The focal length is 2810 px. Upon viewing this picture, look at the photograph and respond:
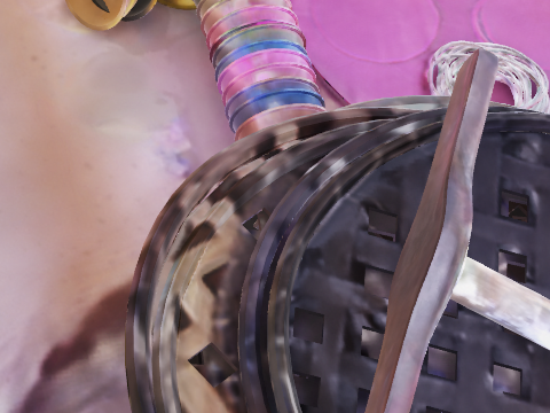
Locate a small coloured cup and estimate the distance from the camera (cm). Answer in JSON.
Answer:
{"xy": [276, 56], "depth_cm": 174.6}

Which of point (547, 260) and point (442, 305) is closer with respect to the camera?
point (442, 305)

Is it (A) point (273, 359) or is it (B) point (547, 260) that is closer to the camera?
(A) point (273, 359)

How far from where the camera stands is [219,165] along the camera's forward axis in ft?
5.311

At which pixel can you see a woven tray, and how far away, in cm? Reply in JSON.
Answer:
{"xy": [155, 269], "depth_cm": 156.3}

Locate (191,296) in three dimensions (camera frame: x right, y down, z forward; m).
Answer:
(-0.046, 0.050, 1.559)

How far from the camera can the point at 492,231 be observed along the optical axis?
5.348 feet

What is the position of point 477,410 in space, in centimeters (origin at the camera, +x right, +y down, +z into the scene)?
(11.2, 11.3, 155.6)

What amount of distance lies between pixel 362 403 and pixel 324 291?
6.7 centimetres

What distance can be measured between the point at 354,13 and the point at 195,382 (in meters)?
0.403

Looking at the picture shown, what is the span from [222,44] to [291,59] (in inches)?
1.81

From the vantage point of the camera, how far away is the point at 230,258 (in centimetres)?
158.1

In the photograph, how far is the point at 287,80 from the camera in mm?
1735

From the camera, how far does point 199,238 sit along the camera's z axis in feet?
5.189

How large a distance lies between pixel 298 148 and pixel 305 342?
14.0 cm

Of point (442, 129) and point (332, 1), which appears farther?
point (332, 1)

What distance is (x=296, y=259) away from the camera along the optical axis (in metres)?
1.570

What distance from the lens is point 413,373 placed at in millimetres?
1501

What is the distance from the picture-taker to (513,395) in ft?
5.189
